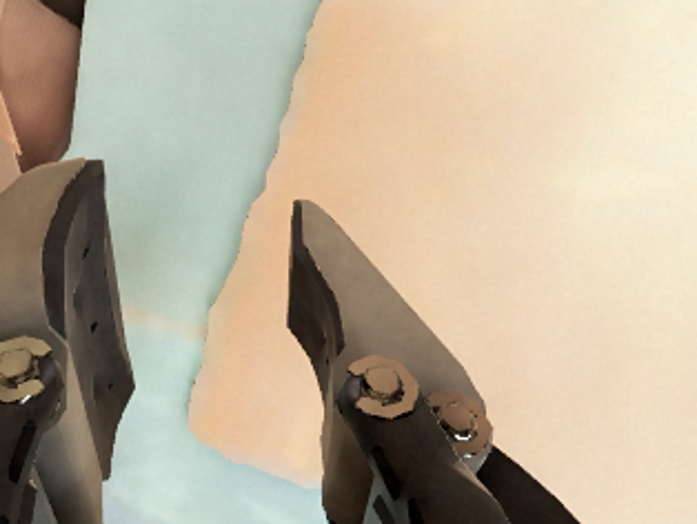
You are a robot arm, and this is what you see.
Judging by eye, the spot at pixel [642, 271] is 273 mm from the camera.
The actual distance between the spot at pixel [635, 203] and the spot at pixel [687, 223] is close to 19 mm.
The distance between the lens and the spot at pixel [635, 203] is 270 mm.
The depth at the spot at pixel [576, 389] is 272 mm.
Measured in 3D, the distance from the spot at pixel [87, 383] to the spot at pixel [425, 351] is 55 mm.
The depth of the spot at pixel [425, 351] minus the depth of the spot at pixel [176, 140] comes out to -137 mm.
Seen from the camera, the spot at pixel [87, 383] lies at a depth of 106 mm.
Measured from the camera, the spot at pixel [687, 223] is 274 mm away.
